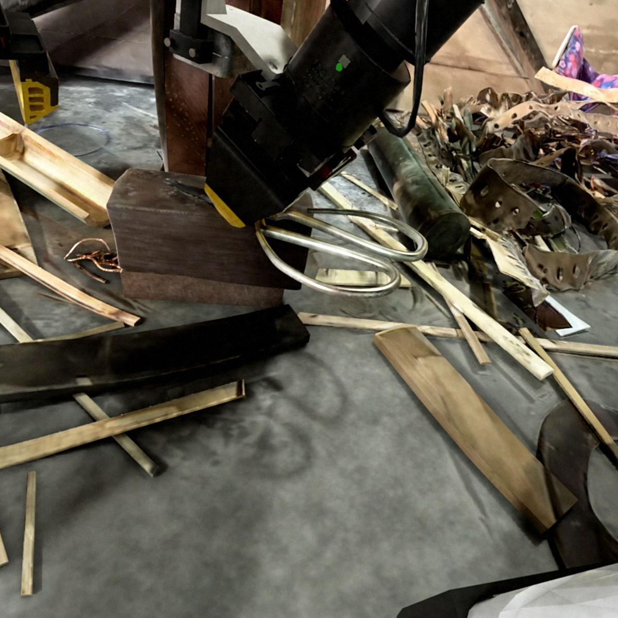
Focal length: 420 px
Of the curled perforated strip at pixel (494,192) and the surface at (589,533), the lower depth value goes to the surface at (589,533).
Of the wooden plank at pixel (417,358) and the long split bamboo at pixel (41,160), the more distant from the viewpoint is the long split bamboo.
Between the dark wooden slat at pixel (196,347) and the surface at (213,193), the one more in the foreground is the surface at (213,193).
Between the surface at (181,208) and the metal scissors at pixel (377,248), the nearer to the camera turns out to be the metal scissors at pixel (377,248).
